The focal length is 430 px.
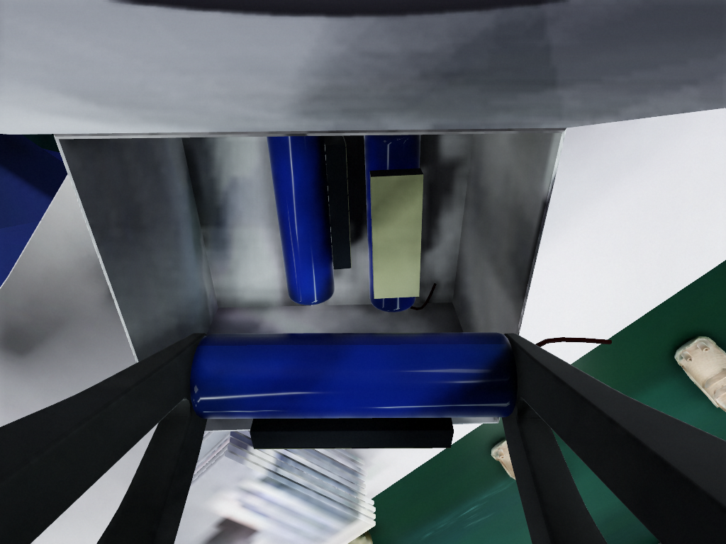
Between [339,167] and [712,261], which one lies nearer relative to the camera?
[339,167]

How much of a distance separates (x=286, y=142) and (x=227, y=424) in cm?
8.8

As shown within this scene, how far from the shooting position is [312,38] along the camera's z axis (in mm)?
18

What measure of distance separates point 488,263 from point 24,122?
0.384ft

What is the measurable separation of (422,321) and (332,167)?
0.074 metres

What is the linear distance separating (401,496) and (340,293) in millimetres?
296

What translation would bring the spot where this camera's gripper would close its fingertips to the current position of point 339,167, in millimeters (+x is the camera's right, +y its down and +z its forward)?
(-5, -53, 38)

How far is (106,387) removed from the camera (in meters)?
0.066

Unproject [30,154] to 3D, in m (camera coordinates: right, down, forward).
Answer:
(-0.430, -0.153, 0.560)

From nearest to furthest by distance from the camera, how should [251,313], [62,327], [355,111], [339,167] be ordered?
[355,111]
[339,167]
[251,313]
[62,327]

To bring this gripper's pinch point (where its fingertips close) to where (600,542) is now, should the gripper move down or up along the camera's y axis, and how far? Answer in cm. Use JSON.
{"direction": "down", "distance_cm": 2.7}

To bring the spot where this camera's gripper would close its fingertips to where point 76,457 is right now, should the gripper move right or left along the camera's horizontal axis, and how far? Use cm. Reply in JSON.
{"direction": "left", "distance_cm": 3.5}

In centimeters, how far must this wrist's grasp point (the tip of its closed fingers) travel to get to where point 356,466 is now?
27.2

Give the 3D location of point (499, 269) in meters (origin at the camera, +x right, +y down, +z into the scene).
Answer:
(0.040, -0.001, 0.127)

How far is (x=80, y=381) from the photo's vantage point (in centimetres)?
29.4

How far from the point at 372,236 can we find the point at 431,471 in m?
0.309

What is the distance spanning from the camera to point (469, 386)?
87 millimetres

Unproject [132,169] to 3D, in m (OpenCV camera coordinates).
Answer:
(-0.061, -0.027, 0.114)

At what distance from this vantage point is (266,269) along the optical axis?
0.176 meters

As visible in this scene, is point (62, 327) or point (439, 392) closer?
point (439, 392)

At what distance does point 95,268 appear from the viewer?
24.9 centimetres

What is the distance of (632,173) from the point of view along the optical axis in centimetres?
23.1

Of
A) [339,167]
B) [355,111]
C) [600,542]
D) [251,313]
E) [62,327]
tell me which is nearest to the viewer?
[355,111]

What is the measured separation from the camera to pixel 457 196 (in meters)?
0.162

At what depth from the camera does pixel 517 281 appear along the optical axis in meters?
0.113

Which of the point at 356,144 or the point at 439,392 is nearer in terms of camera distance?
the point at 439,392

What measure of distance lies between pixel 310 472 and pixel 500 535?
258mm
